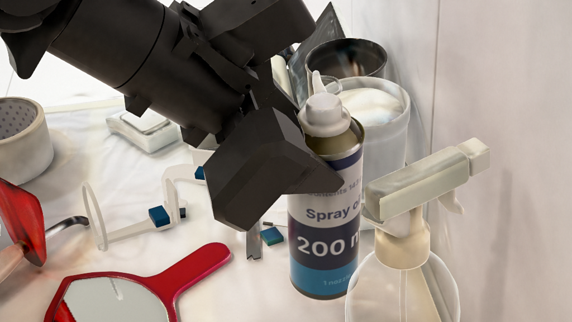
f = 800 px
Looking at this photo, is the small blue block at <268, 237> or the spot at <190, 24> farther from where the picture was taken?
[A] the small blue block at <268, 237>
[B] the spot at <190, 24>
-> [A]
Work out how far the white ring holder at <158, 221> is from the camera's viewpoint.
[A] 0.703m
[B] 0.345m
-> [A]
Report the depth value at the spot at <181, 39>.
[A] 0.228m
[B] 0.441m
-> [B]
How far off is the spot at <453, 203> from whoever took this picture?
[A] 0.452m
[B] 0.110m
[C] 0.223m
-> [A]
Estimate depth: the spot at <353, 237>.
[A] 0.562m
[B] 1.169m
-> [A]
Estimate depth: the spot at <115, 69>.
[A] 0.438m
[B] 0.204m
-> [A]
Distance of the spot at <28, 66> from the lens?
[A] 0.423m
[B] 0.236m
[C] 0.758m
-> [A]
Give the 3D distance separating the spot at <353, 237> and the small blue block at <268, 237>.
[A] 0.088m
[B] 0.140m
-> [B]
